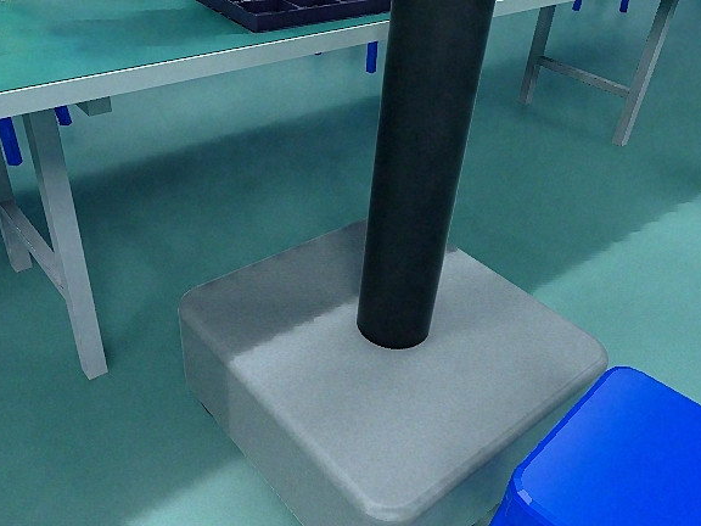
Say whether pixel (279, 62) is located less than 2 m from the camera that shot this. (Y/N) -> N
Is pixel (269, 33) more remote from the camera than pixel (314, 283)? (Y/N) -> N
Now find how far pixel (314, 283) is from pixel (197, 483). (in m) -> around 0.42 m
